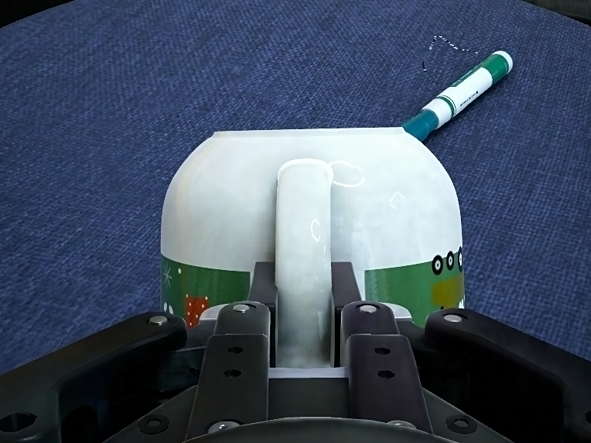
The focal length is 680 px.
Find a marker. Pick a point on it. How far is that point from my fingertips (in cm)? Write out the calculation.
Where the fingertips would meet: pixel (303, 294), depth ≈ 20.2 cm
Marker: pixel (482, 71), depth ≈ 46.1 cm
Ahead = object depth - fingertip depth = 46.1 - 20.2 = 25.9 cm
Right of the fingertips ≈ 12.4 cm
Down from the fingertips ≈ -12.3 cm
Total distance = √(ahead² + right² + down²) = √(25.9² + 12.4² + (-12.3)²) = 31.2 cm
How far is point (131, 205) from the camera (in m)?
0.391
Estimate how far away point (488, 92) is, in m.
0.475
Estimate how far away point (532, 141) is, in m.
0.434
